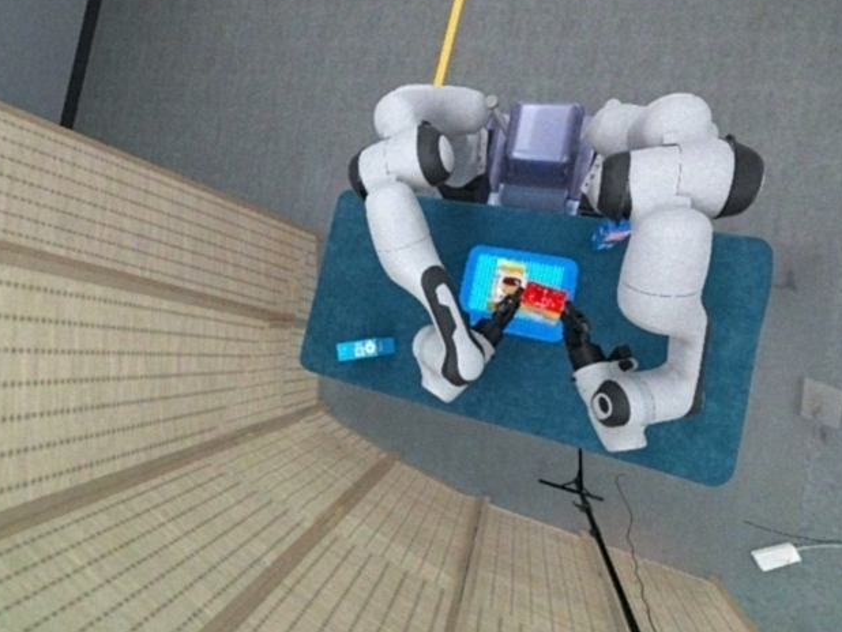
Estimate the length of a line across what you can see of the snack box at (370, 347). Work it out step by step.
Actual size ≈ 19.3 cm
Edges: (337, 352), (393, 344)
Size in pixels = √((393 - 337)² + (352 - 344)²) = 57 px
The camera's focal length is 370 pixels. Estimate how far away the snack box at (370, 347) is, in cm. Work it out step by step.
Distance from the camera = focal length · actual size / size in pixels = 370 · 19.3 / 57 = 125.3 cm
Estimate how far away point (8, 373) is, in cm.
86.0
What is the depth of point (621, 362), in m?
0.795
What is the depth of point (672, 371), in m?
0.682
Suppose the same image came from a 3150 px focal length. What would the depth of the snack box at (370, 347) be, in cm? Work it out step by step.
Distance from the camera = focal length · actual size / size in pixels = 3150 · 19.3 / 57 = 1066.6 cm
